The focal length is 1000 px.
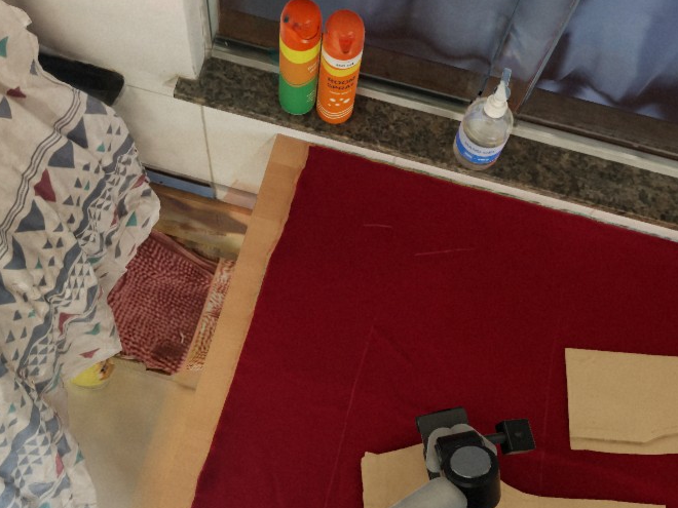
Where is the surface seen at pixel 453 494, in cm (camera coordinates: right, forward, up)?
(12.8, 112.6, -26.9)

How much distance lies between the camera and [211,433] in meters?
1.436

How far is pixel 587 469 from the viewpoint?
1456 millimetres

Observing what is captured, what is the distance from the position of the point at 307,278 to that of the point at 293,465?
280 mm

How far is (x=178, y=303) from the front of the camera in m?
2.011

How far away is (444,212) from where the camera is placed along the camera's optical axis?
5.134 ft

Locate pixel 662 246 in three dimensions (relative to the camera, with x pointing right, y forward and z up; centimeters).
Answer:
(50.0, 157.1, 1.1)

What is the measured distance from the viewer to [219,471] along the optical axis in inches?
55.84

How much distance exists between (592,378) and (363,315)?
350 millimetres

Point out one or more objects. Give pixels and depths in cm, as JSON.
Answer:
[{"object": "multicoloured spray can", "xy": [293, 69], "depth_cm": 135.5}, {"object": "orange spray can", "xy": [342, 92], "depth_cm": 139.1}, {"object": "clear pump bottle", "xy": [482, 128], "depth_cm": 136.7}]

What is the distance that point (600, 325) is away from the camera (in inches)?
60.02

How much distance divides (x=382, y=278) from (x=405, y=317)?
0.227 ft

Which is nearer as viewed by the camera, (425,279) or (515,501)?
(515,501)

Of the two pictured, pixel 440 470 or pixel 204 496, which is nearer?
pixel 440 470

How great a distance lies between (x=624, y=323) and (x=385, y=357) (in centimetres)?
36.6

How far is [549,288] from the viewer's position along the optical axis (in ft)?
5.044

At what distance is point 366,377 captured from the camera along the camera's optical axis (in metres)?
1.475

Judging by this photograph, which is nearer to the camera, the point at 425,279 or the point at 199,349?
the point at 425,279
